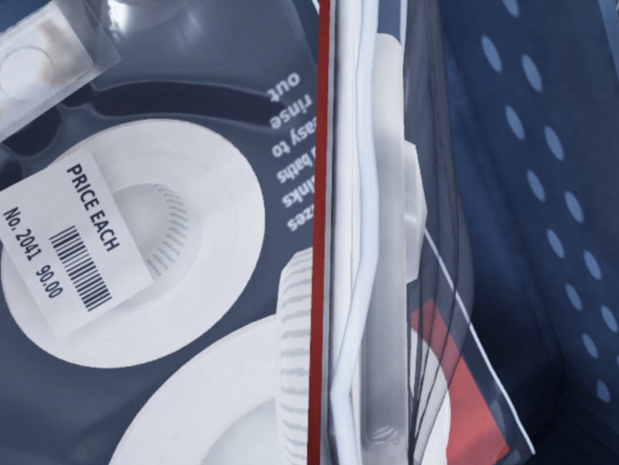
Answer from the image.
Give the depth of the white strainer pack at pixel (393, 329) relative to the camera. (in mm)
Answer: 89 mm.
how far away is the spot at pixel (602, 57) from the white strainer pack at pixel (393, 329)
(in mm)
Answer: 251 mm.
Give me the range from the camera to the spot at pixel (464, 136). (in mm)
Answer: 411 mm.
